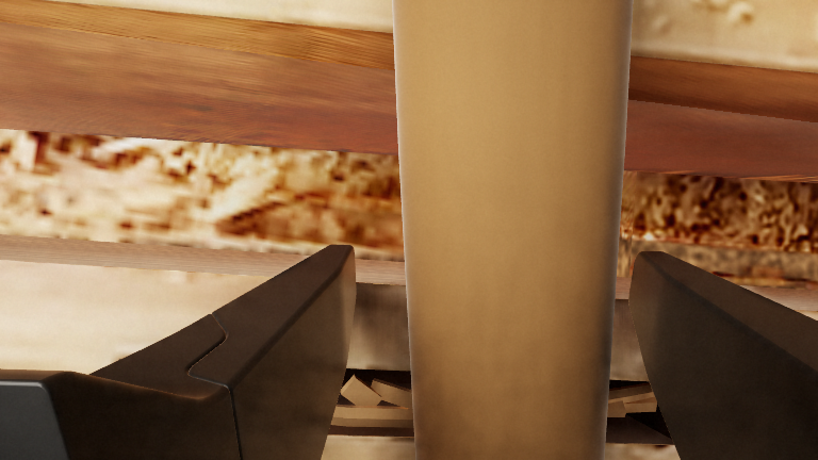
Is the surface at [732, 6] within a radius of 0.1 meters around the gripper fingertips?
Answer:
Yep.
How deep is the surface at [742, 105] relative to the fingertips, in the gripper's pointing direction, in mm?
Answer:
48 millimeters.
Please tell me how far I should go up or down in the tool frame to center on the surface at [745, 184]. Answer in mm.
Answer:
53 millimeters down.
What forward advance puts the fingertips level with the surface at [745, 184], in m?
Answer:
0.19 meters.
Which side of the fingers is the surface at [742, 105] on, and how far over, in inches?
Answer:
2 inches to the right.
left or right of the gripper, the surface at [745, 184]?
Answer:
Right.
